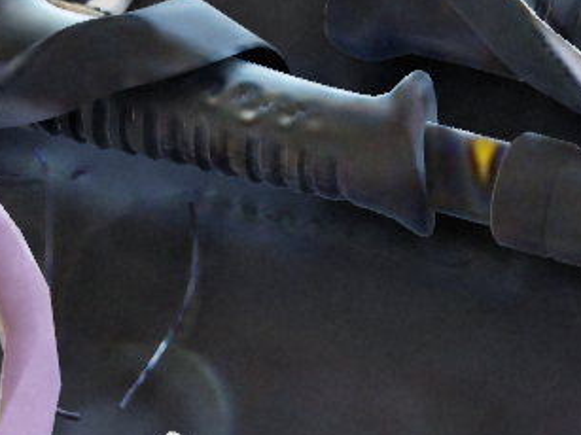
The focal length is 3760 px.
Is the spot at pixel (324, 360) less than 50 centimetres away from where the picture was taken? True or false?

False.

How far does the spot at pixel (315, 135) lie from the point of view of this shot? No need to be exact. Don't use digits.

Seventy-six centimetres.

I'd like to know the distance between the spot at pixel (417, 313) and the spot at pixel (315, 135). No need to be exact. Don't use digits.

Four centimetres.

